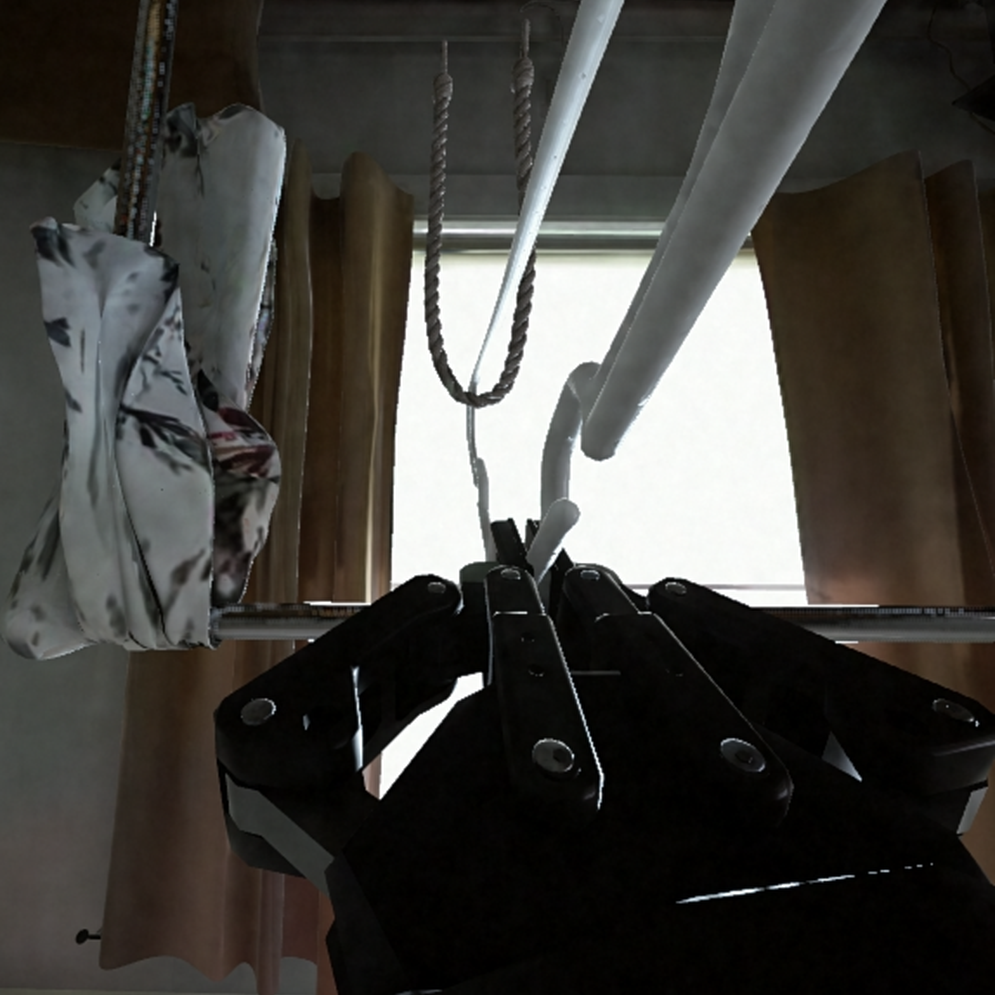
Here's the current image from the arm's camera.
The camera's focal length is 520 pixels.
[request] Calculate the tool-frame translation, excluding approach, that aligns the gripper with the clothes rack seen at [158, 42]. [m] Tell me briefly.
[reply] Translate 0.218 m left and 0.253 m up.
[request] Question for the scene: gripper goes 0.4 m ahead in its facing direction — is the clothes rack seen at [158, 42] still beyond it?
[reply] No
[request] Lateral offset, tool tip to the floral white cloth seen at [158, 524]? [m] Reply in plain English.
[reply] Roughly 0.180 m left for the floral white cloth seen at [158, 524].
[request] How far does the arm still need to advance before the fingertips are even with the floral white cloth seen at [158, 524]? [m] Tell me briefly.
[reply] Approximately 0.116 m.
[request] I need the approach-axis distance from the fingertips to the grey rope seen at [510, 366]. [m] Tell me briefly.
[reply] Around 0.203 m to go.
